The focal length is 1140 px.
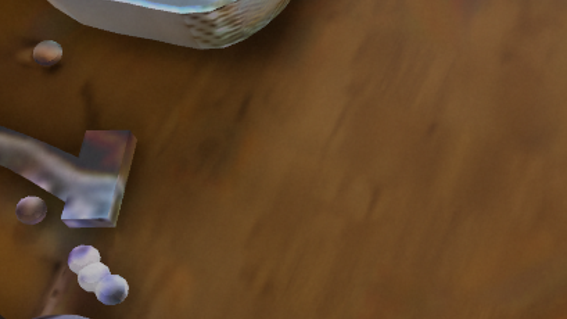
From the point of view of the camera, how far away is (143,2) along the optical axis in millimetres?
249

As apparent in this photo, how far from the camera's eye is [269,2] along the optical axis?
25.8 cm

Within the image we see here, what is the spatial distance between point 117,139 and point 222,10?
0.04m

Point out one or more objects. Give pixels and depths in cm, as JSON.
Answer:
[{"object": "curved whitish strip", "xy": [106, 168], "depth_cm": 25.6}]

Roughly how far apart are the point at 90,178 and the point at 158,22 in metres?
0.04

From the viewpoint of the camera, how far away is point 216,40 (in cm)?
26.2

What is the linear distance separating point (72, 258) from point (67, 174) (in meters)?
0.02

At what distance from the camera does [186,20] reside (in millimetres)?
250

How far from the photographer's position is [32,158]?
0.855 ft

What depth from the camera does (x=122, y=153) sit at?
25.7 centimetres

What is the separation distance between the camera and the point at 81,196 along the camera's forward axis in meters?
0.25

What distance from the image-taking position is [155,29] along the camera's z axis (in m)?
0.26

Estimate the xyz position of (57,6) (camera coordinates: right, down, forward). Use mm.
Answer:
(-54, -37, 274)

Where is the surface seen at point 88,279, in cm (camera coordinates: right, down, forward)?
(-4.2, 2.6, 24.6)
